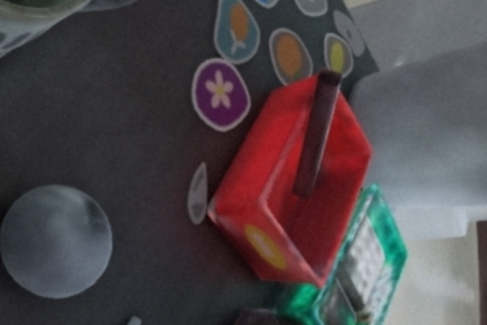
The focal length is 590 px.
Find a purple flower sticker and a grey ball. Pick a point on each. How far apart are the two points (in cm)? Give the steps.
Purple flower sticker: pixel (214, 86), depth ≈ 43.1 cm
Grey ball: pixel (70, 239), depth ≈ 26.6 cm
Gap across the image ≈ 12.4 cm
Depth gap = 43.1 - 26.6 = 16.5 cm
Total distance = √(gap across the image² + depth gap²) = √(12.4² + 16.5²) = 20.6 cm
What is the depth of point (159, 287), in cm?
37.3
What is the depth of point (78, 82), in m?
0.347
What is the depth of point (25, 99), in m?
0.321
